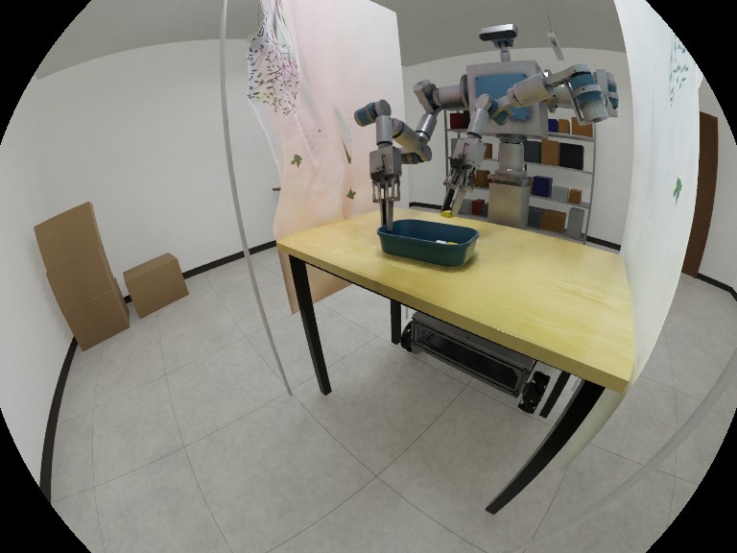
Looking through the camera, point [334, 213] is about 103 cm away.
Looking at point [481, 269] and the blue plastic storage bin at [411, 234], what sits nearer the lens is point [481, 269].
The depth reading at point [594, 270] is 51 cm.
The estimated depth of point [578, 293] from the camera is 43 cm.
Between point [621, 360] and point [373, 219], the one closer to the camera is point [621, 360].
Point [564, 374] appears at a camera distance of 78 cm.
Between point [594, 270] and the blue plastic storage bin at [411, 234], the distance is 52 cm.
